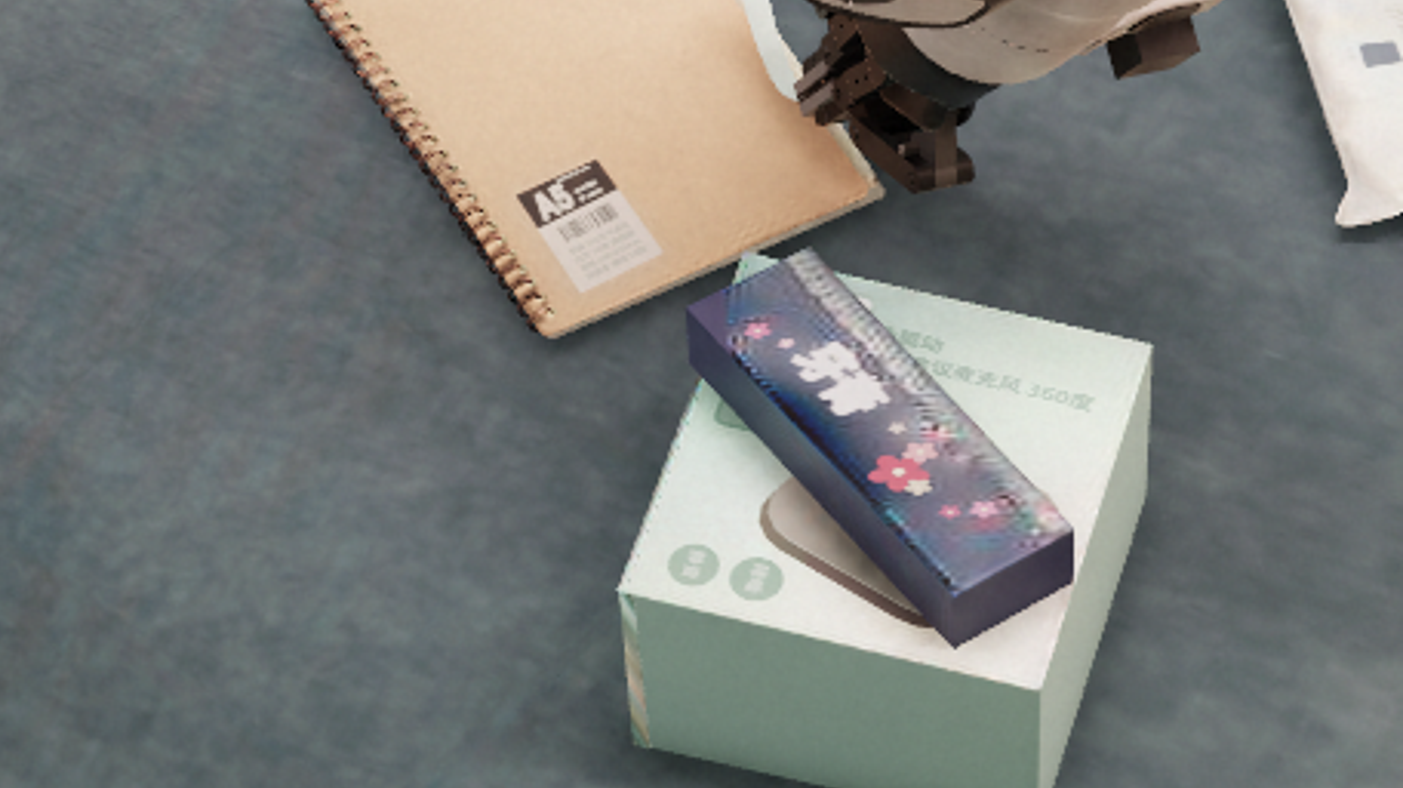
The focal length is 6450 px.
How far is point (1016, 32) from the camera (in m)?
2.361
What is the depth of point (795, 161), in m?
2.597
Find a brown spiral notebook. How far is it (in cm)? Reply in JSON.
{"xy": [607, 66], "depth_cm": 263.1}
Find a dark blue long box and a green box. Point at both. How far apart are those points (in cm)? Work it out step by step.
Dark blue long box: pixel (786, 389), depth ~ 237.7 cm
Green box: pixel (844, 697), depth ~ 238.4 cm
Offset across the image ~ 11.6 cm
Depth offset = 238.4 - 237.7 = 0.7 cm
Total distance = sqrt(offset across the image**2 + depth offset**2) = sqrt(11.6**2 + 0.7**2) = 11.6 cm
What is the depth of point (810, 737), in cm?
241.3
